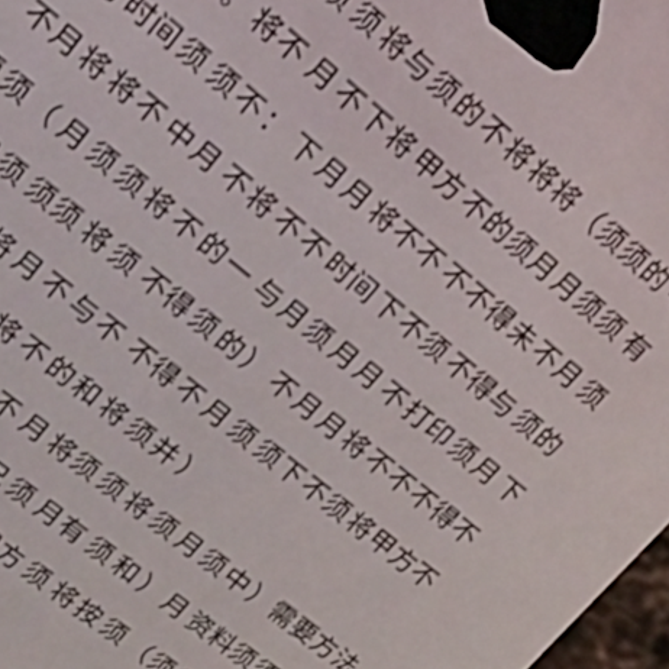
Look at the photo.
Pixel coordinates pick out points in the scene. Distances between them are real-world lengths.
Let me check the distance from the point at <173, 60> to the point at <481, 320>. Say it as you would aloud.
Answer:
Fifty-two millimetres.
Depth reading at the point at <487, 226>? Say it as you would aloud.
Answer:
One hundred sixty-one millimetres.
Calculate the distance from the point at <487, 226> to the point at <36, 20>. Say it as you would aloud.
Answer:
Sixty-two millimetres.
